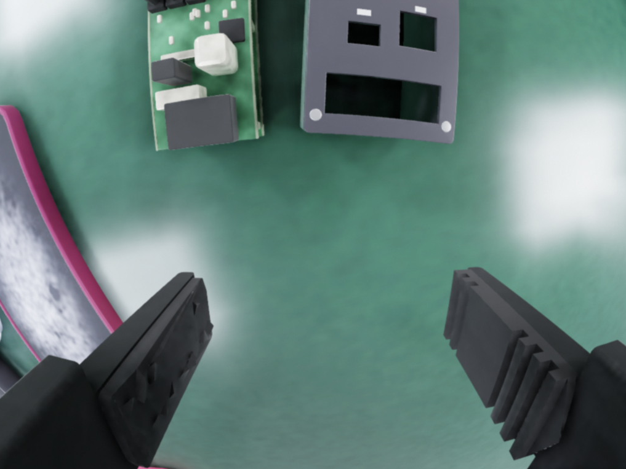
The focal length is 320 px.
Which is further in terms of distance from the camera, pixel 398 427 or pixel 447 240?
pixel 398 427

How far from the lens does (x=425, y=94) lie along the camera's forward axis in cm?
9.1

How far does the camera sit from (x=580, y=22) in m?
0.10

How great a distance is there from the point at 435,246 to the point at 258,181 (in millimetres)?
81

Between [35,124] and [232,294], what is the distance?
125 mm

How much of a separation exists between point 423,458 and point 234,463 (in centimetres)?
14.3

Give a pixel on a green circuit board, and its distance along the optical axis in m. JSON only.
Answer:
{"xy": [199, 104], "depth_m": 0.082}

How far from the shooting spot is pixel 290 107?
4.45 inches

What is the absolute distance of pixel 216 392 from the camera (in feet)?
0.52

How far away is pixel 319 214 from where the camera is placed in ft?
0.42

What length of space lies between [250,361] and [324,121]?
0.12 m

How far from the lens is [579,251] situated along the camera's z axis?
0.14m

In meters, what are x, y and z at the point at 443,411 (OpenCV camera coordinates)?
(0.085, 0.116, 0.178)

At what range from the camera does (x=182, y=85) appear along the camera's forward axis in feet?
0.29

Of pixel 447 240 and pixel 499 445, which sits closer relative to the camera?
pixel 447 240

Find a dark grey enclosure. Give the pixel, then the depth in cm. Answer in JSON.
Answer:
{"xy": [432, 69], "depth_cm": 7.1}

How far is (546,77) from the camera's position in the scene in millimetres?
111

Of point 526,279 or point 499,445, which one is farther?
point 499,445

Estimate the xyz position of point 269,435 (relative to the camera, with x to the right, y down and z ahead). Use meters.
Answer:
(-0.027, 0.126, 0.175)
